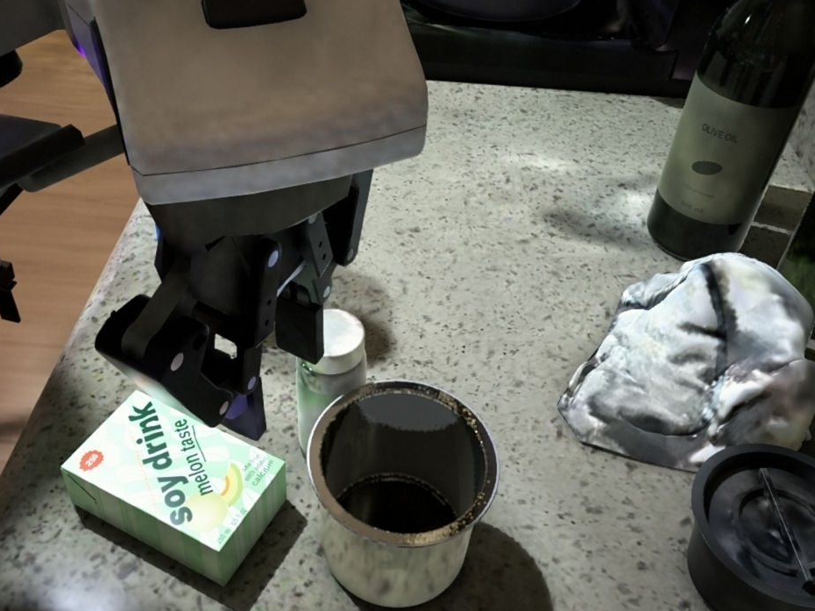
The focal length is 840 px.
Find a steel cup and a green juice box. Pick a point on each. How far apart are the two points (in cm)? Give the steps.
Steel cup: at (382, 444), depth ≈ 49.7 cm
Green juice box: at (133, 464), depth ≈ 47.6 cm
Gap across the image ≈ 14.2 cm
Depth gap = 49.7 − 47.6 = 2.1 cm
Distance = √(gap across the image² + depth gap²) = √(14.2² + 2.1²) = 14.4 cm
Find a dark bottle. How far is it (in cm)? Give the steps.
Location: (740, 97)
Edge pixels: (687, 97), (791, 133)
Span in pixels = √((791 − 687)² + (133 − 97)²) = 110 px
Physical span ≈ 7.8 cm
Distance = focal length × physical span ÷ span in pixels = 840 × 7.8 ÷ 110 = 59.6 cm
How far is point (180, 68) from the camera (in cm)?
16.8
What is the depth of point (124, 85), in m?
0.17
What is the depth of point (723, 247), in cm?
67.7
